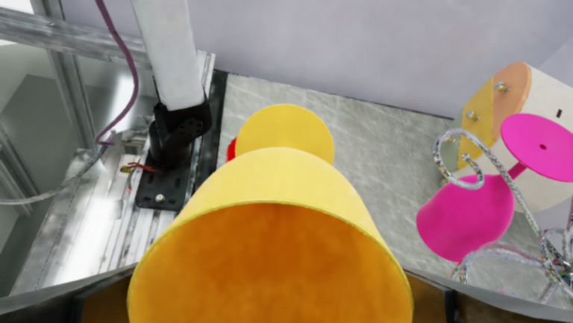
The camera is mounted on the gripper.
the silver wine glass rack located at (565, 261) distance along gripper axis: 7.5 centimetres
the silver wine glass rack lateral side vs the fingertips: right
